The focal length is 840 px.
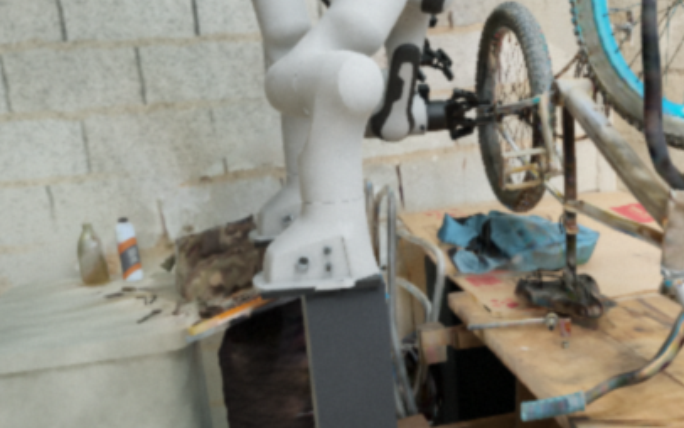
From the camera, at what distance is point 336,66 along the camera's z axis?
1.373 meters

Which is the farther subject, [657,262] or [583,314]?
[657,262]

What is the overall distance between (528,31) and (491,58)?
329mm

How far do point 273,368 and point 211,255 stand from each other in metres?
0.426

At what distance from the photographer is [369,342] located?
1484mm

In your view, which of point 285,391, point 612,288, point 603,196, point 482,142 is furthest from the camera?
point 603,196

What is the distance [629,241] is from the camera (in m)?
2.370

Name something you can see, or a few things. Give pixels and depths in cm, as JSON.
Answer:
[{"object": "orange edged panel", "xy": [196, 331], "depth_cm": 205.6}, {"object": "white bottle", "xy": [135, 263], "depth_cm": 273.6}, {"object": "metal chair frames", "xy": [433, 314], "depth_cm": 217.8}]

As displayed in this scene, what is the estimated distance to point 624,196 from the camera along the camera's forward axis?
2.954 meters

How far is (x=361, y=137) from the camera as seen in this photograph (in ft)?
4.782

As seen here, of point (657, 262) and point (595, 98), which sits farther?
point (657, 262)

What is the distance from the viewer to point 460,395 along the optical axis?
242.9 cm

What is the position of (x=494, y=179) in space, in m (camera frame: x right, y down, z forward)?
(0.403, -0.094, 2.228)

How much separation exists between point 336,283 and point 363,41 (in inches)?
16.42

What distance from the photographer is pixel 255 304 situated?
2.076 m

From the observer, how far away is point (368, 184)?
2.261 m

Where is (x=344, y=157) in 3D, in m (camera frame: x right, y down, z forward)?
(0.005, -0.094, 1.444)

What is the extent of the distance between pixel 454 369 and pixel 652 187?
1.187 m
